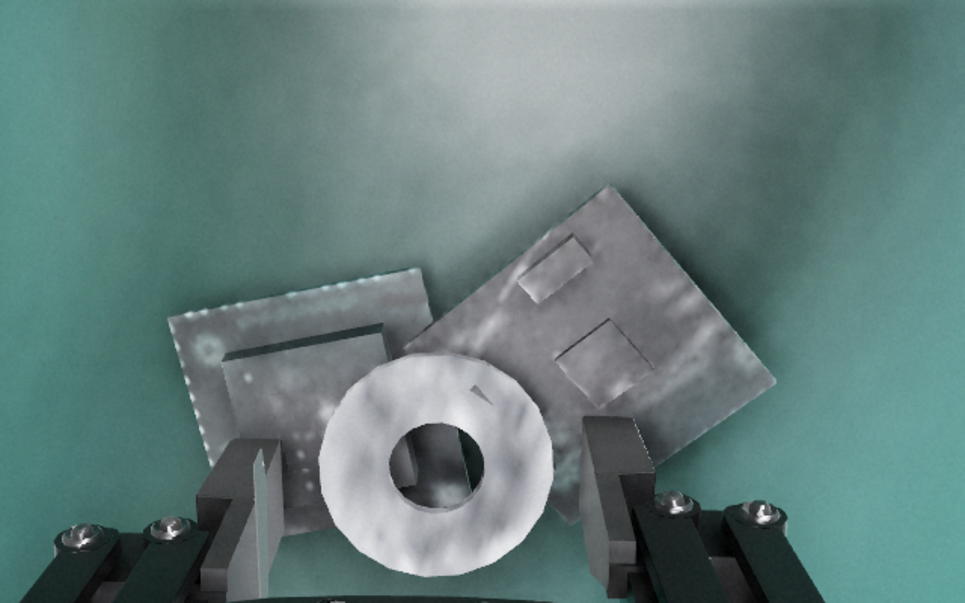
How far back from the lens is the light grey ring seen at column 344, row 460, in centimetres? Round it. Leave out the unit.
17
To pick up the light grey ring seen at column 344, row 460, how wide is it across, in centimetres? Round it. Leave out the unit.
3
